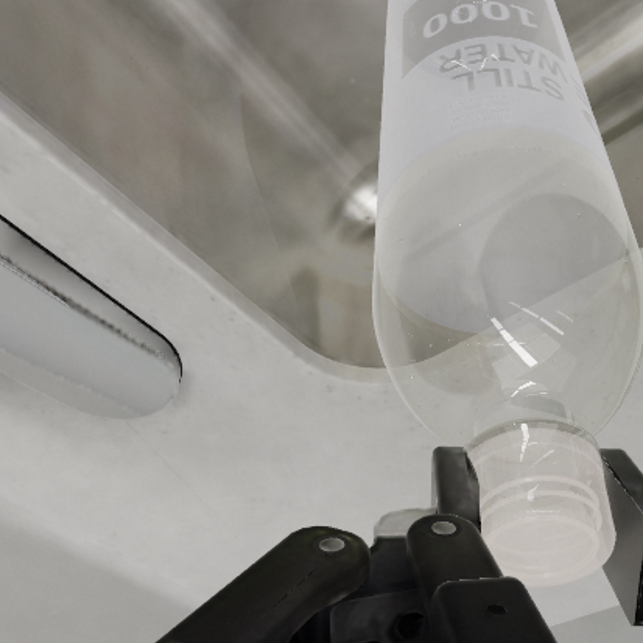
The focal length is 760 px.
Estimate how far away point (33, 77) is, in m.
0.28
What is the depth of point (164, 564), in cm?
45.8
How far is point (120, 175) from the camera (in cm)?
30.0
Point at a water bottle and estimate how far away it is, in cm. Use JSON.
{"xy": [511, 125], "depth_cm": 20.0}
